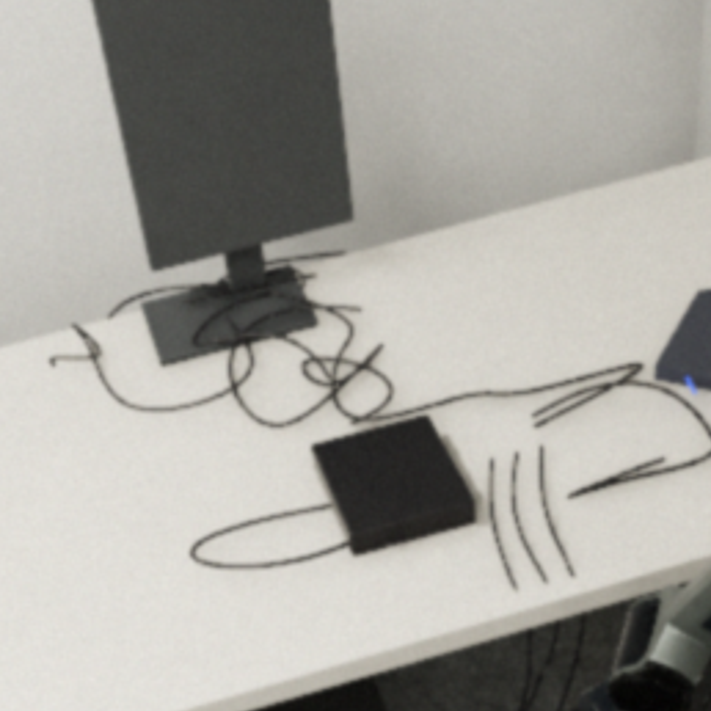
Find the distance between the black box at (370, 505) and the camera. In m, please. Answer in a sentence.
The range from the camera to the black box at (370, 505) is 1.61 m.
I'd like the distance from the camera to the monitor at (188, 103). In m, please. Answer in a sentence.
The camera sees the monitor at (188, 103) at a depth of 1.80 m.
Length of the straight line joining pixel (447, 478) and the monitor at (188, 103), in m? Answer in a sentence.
The vector from pixel (447, 478) to the monitor at (188, 103) has a length of 0.55 m.
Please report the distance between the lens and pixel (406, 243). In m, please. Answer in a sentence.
From where the picture was taken, pixel (406, 243) is about 2.07 m away.
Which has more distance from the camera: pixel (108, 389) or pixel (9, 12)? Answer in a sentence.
Between pixel (108, 389) and pixel (9, 12), the one that lies farther from the camera is pixel (9, 12).
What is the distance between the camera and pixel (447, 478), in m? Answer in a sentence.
The camera sees pixel (447, 478) at a depth of 1.63 m.
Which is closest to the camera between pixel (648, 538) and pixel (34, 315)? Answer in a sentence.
Checking pixel (648, 538) against pixel (34, 315), the one with less depth is pixel (648, 538).
